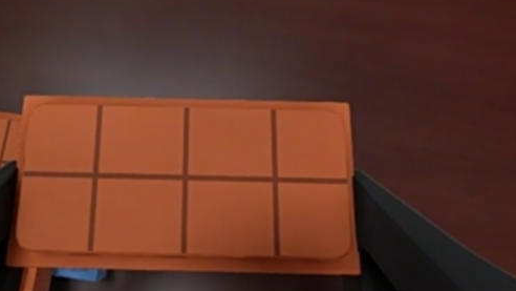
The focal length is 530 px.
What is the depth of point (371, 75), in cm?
20.8
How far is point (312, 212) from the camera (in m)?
0.094
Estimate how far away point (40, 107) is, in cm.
9.9
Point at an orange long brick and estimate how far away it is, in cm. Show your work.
Location: (217, 203)
Edges: (16, 180), (352, 188)
Span in the image = √((352 - 16)² + (188 - 180)²) = 336 px
Physical span ≈ 6.0 cm
Depth = focal length × physical span / span in the image = 530 × 6.0 / 336 = 9.5 cm
